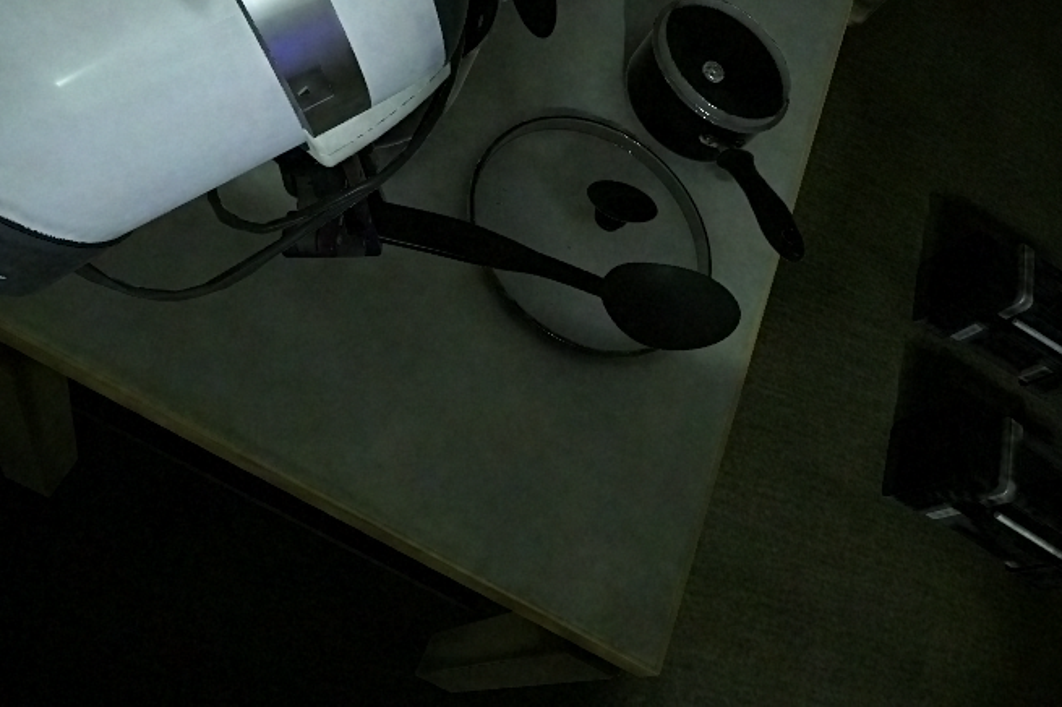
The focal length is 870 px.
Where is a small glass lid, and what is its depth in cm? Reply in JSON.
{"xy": [707, 51], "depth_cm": 84.0}
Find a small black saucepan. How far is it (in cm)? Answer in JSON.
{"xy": [670, 128], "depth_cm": 81.2}
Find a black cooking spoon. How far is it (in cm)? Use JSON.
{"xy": [652, 315], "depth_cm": 60.0}
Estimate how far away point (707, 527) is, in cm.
123.0
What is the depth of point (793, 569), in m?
1.263
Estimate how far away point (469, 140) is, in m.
0.750
